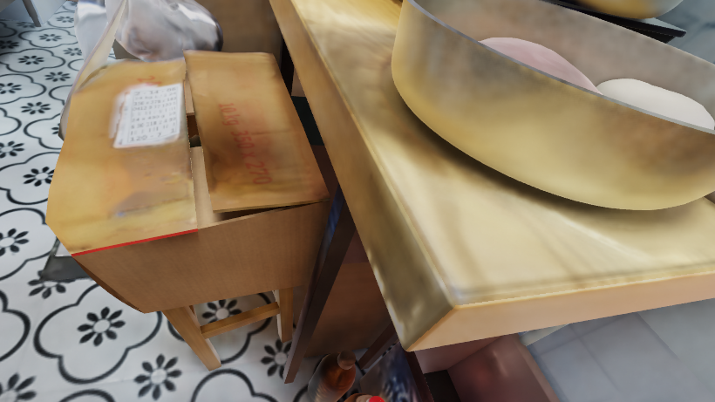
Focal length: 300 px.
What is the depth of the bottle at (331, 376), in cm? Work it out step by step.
True size: about 8.2 cm
Endpoints: (316, 368), (350, 387)
Size in pixels = sqrt((350 - 316)^2 + (387 - 368)^2) = 39 px
Distance from the camera = focal length * true size / size in pixels = 300 * 8.2 / 39 = 63.1 cm
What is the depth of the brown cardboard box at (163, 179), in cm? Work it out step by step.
True size: about 28.8 cm
Endpoints: (48, 201), (312, 153)
Size in pixels = sqrt((312 - 48)^2 + (201 - 153)^2) = 268 px
Distance from the camera = focal length * true size / size in pixels = 300 * 28.8 / 268 = 32.2 cm
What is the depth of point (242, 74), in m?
0.459
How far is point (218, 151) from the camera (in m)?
0.343
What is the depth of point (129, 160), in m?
0.352
